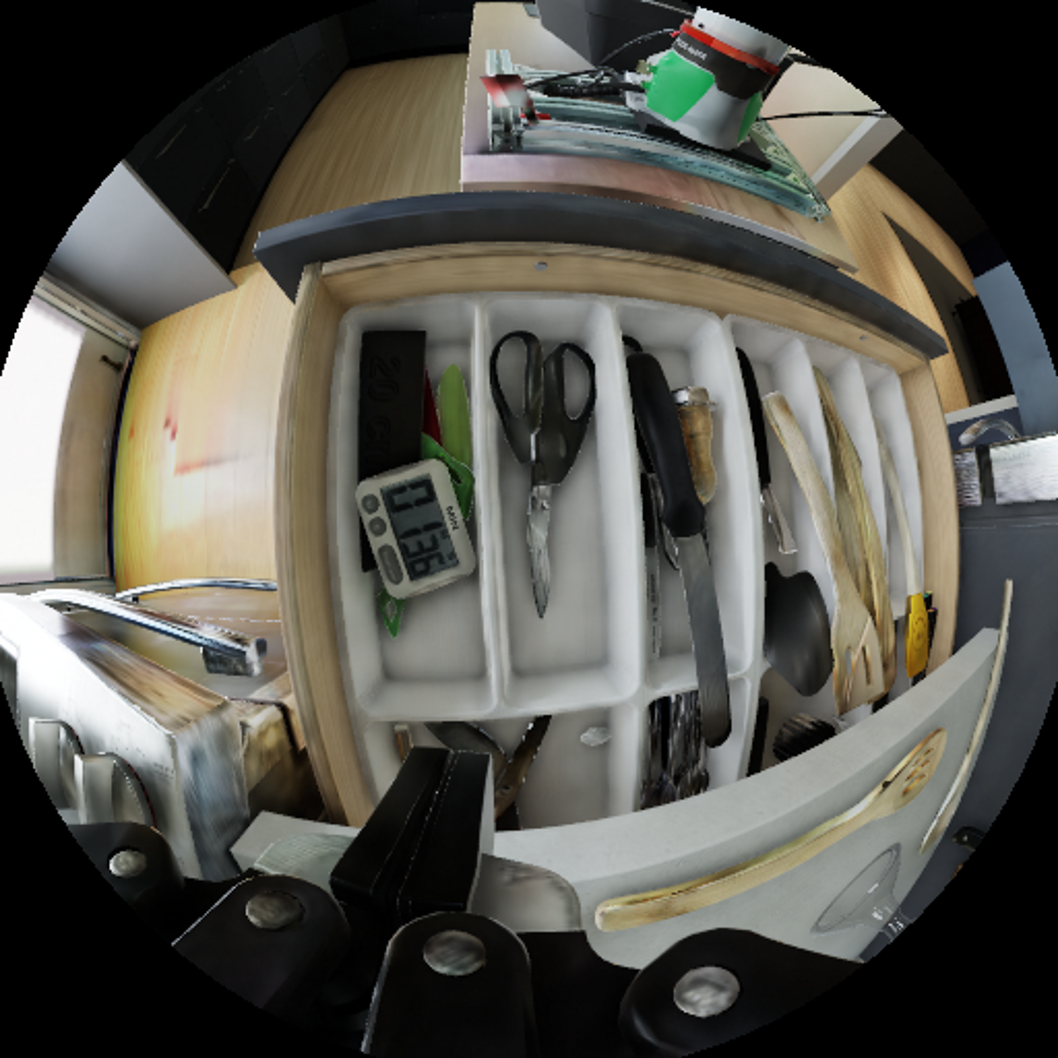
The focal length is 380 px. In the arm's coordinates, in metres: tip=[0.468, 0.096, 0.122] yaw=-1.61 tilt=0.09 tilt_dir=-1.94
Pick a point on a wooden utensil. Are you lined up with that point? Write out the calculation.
Wooden utensil: pixel (649, 914)
Spot straight below the gripper: (483, 611)
Gap right in the image ≈ 0.072 m
Gap up in the image ≈ -0.121 m
Image right, in the arm's axes = (cos(yaw), sin(yaw)) = (cos(-1.61), sin(-1.61)) = (-0.039, -0.999)
Image up, in the arm's axes = (-sin(yaw), cos(yaw)) = (0.999, -0.039)
Move = gap right · image right + gap up · image up = 0.072 · (-0.039, -0.999) + (-0.121) · (0.999, -0.039) = (-0.124, -0.067) m
Goal = tip + move = (0.468, 0.096) + (-0.124, -0.067) = (0.344, 0.029) m
Distance to move = √((-0.124)² + (-0.067)²) = 0.141 m
Lined up (within 0.02 m)? 0.141 ≥ 0.02, so no
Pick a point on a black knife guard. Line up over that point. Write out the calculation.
Black knife guard: pixel (391, 385)
Spot straight below the gripper: (483, 611)
Gap right in the image ≈ -0.067 m
Gap up in the image ≈ 0.153 m
Image right, in the arm's axes = (cos(yaw), sin(yaw)) = (cos(-1.61), sin(-1.61)) = (-0.039, -0.999)
Image up, in the arm's axes = (-sin(yaw), cos(yaw)) = (0.999, -0.039)
Move = gap right · image right + gap up · image up = -0.067 · (-0.039, -0.999) + 0.153 · (0.999, -0.039) = (0.155, 0.061) m
Goal = tip + move = (0.468, 0.096) + (0.155, 0.061) = (0.623, 0.157) m
Distance to move = √(0.155² + 0.061²) = 0.167 m
Lined up before the move (within 0.02 m)? 0.167 ≥ 0.02, so no
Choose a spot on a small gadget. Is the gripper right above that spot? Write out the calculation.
Small gadget: pixel (428, 548)
Spot straight below the gripper: (483, 611)
Gap right in the image ≈ -0.036 m
Gap up in the image ≈ 0.042 m
Image right, in the arm's axes = (cos(yaw), sin(yaw)) = (cos(-1.61), sin(-1.61)) = (-0.039, -0.999)
Image up, in the arm's axes = (-sin(yaw), cos(yaw)) = (0.999, -0.039)
Move = gap right · image right + gap up · image up = -0.036 · (-0.039, -0.999) + 0.042 · (0.999, -0.039) = (0.043, 0.034) m
Goal = tip + move = (0.468, 0.096) + (0.043, 0.034) = (0.511, 0.130) m
Distance to move = √(0.043² + 0.034²) = 0.055 m
Lined up (within 0.02 m)? 0.055 ≥ 0.02, so no
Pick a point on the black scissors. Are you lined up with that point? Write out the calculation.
Black scissors: pixel (530, 439)
Spot straight below the gripper: (483, 611)
Gap right in the image ≈ 0.030 m
Gap up in the image ≈ 0.114 m
Image right, in the arm's axes = (cos(yaw), sin(yaw)) = (cos(-1.61), sin(-1.61)) = (-0.039, -0.999)
Image up, in the arm's axes = (-sin(yaw), cos(yaw)) = (0.999, -0.039)
Move = gap right · image right + gap up · image up = 0.030 · (-0.039, -0.999) + 0.114 · (0.999, -0.039) = (0.113, -0.034) m
Goal = tip + move = (0.468, 0.096) + (0.113, -0.034) = (0.581, 0.062) m
Distance to move = √(0.113² + (-0.034)²) = 0.118 m
Lined up (within 0.02 m)? 0.118 ≥ 0.02, so no
